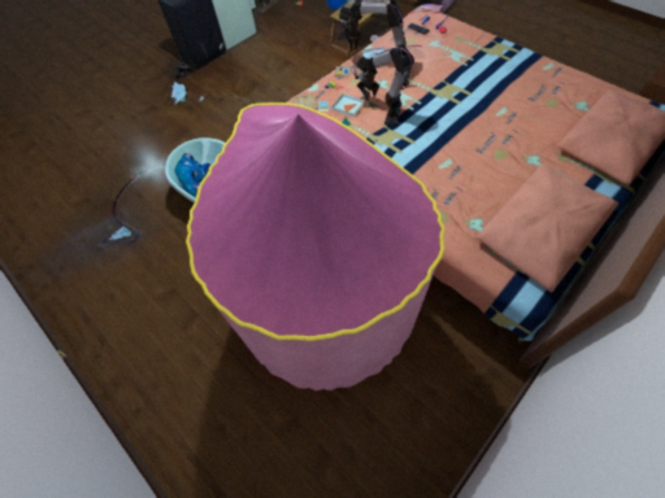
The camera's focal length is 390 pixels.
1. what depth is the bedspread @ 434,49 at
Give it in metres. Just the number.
2.84
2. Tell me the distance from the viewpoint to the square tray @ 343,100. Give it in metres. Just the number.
2.63
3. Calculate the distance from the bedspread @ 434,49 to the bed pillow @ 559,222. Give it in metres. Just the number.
1.67
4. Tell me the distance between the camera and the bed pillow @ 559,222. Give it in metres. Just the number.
1.87
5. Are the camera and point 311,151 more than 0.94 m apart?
yes
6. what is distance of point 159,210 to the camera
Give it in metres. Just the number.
2.77
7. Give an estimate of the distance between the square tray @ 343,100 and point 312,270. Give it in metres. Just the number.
1.65
